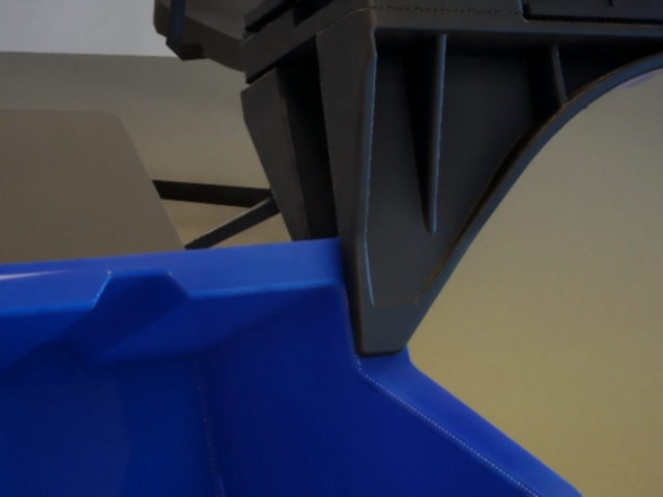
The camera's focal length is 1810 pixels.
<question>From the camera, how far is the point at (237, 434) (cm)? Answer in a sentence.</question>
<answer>I'd say 47.4 centimetres.</answer>
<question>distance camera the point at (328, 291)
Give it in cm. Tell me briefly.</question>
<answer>Maybe 43.9 centimetres.</answer>
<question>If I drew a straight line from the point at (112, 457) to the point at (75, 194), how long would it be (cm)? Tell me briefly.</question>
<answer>About 103.5 centimetres, straight-line.</answer>
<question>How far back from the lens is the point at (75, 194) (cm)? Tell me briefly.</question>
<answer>Looks like 148.7 centimetres.</answer>
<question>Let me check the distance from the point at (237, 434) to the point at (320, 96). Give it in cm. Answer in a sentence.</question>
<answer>My estimate is 9.1 centimetres.</answer>
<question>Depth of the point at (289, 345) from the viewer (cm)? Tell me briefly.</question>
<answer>About 45.4 centimetres from the camera.</answer>
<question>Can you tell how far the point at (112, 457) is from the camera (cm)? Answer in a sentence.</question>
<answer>The camera is 46.8 centimetres from the point at (112, 457).</answer>
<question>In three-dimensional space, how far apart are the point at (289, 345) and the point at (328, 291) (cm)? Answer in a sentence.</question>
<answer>It comes to 2.3 centimetres.</answer>
